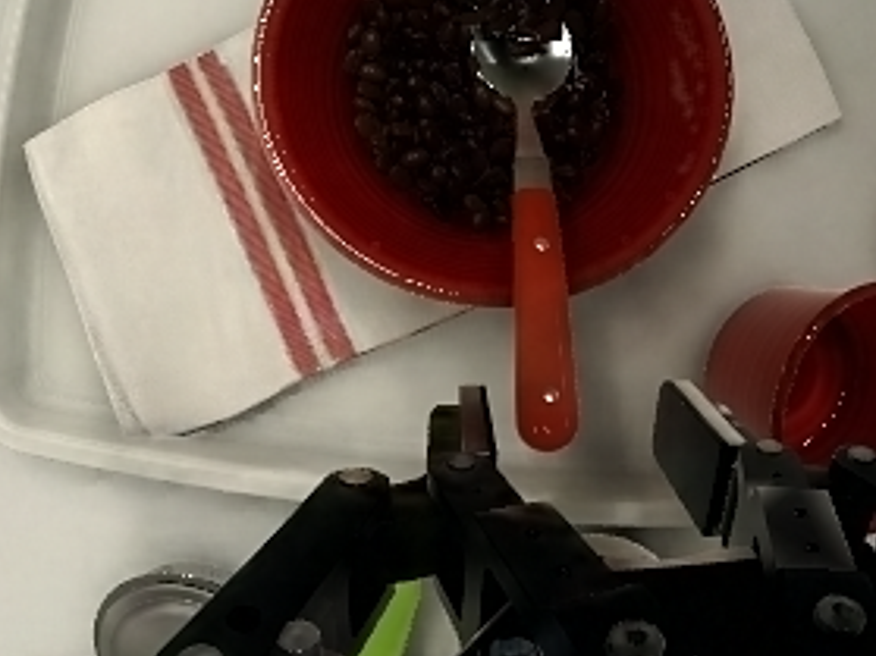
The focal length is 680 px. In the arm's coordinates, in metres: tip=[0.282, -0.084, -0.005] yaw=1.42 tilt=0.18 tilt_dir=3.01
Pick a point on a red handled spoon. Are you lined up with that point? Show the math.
Red handled spoon: at (535, 409)
Going straight down, the gripper lands at: (553, 396)
Offset right in the picture ≈ -0.005 m
Offset up in the picture ≈ -0.004 m
Picture right, in the arm's axes = (cos(yaw), sin(yaw)) = (cos(1.42), sin(1.42)) = (0.150, 0.989)
Picture up, in the arm's axes = (-sin(yaw), cos(yaw)) = (-0.989, 0.150)
Move = offset right × picture right + offset up × picture up = -0.005 × (0.150, 0.989) + (-0.004) × (-0.989, 0.150) = (0.003, -0.006) m
Target = tip + move = (0.282, -0.084) + (0.003, -0.006) = (0.285, -0.090) m
Length of the move = √(0.003² + (-0.006)²) = 0.007 m
Lined up (within 0.02 m)? 0.007 < 0.02, so yes
